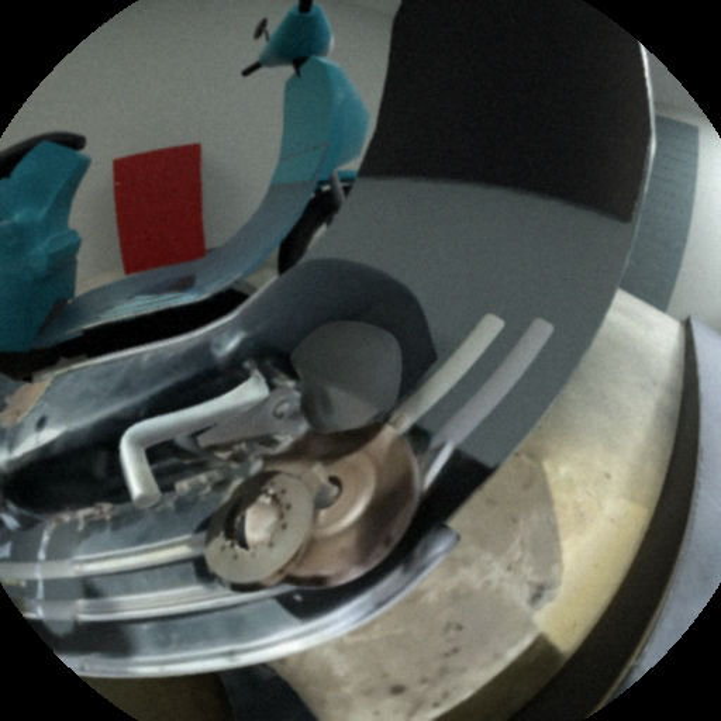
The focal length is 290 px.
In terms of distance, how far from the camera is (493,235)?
0.743 feet

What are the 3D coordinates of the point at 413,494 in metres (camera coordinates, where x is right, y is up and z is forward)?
(0.027, -0.069, 0.137)

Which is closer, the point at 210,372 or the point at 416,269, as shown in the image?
the point at 210,372

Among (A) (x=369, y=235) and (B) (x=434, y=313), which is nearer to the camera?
(B) (x=434, y=313)

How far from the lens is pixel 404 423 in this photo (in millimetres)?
198

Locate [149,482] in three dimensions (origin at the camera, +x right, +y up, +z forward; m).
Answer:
(-0.108, -0.062, 0.113)

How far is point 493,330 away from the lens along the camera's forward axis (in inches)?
7.87

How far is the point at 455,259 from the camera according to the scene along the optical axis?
0.253 metres

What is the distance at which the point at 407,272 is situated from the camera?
0.941 feet

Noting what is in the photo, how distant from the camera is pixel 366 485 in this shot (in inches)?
6.40

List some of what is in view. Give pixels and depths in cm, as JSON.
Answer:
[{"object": "toothed metal disc", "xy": [282, 558], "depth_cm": 13.0}, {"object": "dark grey rounded plate", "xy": [366, 375], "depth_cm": 16.4}, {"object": "grey metal bracket", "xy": [266, 430], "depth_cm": 19.2}]

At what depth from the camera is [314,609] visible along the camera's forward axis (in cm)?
12.7

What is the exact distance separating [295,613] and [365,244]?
0.382 metres

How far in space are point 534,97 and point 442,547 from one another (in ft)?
1.255

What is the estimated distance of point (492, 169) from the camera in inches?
8.76

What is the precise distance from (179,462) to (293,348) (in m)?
0.133

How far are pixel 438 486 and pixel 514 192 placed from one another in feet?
0.832

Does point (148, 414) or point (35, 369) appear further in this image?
point (35, 369)
